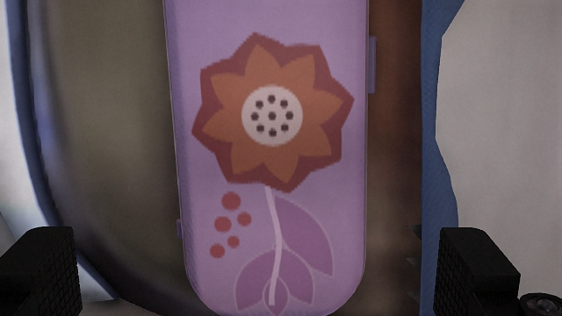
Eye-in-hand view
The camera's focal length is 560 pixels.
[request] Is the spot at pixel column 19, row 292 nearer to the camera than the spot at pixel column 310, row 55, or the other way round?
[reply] The nearer one is the spot at pixel column 19, row 292.
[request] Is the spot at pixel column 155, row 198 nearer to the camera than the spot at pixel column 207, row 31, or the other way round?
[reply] The nearer one is the spot at pixel column 207, row 31.
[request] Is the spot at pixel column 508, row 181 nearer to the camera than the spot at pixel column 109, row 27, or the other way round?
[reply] The nearer one is the spot at pixel column 508, row 181.
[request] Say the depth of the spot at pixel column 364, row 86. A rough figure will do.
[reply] Roughly 22 centimeters.
